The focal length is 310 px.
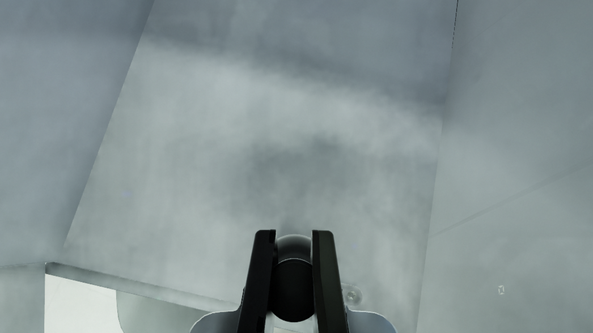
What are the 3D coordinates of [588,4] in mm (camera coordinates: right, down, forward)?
(110, -61, 116)

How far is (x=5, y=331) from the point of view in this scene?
17.2 cm

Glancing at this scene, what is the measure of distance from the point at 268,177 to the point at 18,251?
146 mm

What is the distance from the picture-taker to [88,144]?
0.208 meters

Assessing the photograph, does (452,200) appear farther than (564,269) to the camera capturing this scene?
Yes

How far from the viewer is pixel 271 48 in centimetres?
23.9

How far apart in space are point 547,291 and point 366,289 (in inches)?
4.36

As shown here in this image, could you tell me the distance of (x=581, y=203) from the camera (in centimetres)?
10.1

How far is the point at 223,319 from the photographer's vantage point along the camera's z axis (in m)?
0.077

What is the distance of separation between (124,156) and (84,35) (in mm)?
79

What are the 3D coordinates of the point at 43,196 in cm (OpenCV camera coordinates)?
(-14.7, 1.8, 18.1)

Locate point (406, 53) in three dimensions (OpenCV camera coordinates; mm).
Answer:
(85, -88, 240)

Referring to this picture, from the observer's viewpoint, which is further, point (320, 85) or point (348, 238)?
point (320, 85)

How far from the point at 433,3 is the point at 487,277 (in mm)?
214

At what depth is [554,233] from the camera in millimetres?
109

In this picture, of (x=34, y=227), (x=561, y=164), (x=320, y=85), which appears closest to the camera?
(x=561, y=164)

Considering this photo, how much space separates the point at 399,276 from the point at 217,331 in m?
0.160

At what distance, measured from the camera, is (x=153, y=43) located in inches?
9.40

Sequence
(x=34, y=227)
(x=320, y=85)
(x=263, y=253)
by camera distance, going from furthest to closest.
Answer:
(x=320, y=85) > (x=34, y=227) > (x=263, y=253)

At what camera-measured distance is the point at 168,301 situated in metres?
0.204

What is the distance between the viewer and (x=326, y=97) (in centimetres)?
23.1

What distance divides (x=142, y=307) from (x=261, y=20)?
319 millimetres
